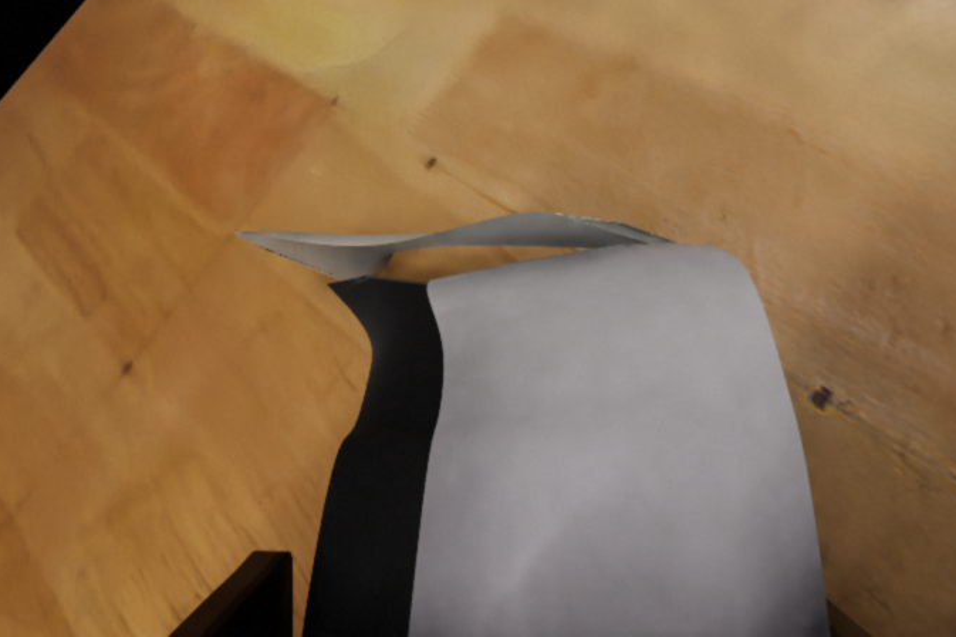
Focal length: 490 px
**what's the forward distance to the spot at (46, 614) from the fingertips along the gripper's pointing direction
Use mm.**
84 millimetres.

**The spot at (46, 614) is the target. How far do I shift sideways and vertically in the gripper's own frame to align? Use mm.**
Left: 181 millimetres, down: 66 millimetres.

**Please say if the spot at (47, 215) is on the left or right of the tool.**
Left.

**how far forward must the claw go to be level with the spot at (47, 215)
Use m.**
0.153 metres.

